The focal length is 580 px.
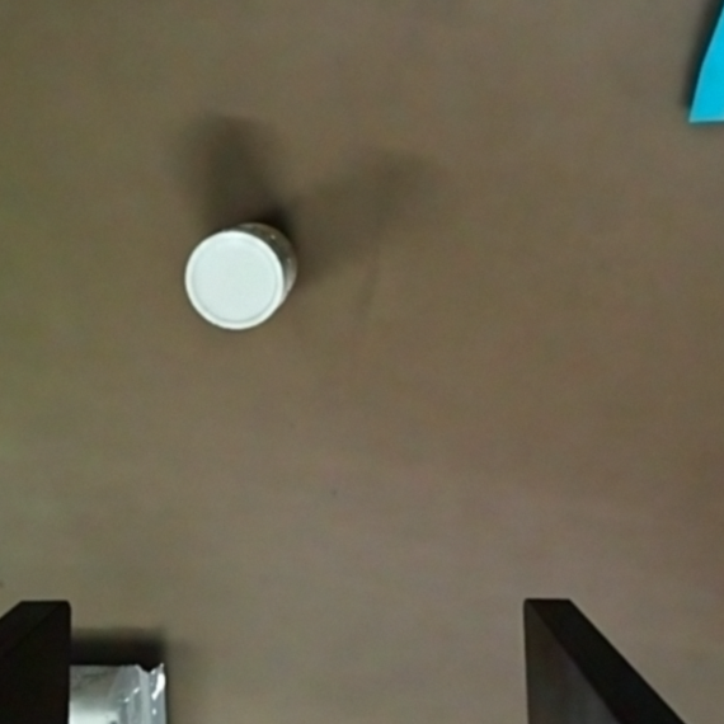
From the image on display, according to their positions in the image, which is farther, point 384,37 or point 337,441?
point 337,441

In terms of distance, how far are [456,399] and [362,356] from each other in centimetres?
4.5

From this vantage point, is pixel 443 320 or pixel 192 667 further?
pixel 192 667

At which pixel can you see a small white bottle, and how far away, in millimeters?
(229,269), 186 millimeters

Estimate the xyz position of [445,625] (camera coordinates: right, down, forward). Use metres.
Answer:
(0.039, 0.123, 0.283)

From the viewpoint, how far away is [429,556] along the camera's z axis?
27.3 cm

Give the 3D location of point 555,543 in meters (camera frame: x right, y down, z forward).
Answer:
(0.087, 0.081, 0.272)

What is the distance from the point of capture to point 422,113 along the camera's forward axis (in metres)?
0.219

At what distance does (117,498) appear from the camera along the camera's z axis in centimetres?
26.0

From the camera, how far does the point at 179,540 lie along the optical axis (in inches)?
10.51

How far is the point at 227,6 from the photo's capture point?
20.6cm

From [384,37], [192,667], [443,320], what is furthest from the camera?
[192,667]

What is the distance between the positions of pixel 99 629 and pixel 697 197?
325 mm

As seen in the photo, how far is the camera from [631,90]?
0.219m

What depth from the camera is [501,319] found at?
0.796 feet

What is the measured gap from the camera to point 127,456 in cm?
25.5

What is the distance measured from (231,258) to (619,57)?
0.544ft

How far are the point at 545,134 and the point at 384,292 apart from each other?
3.48 inches
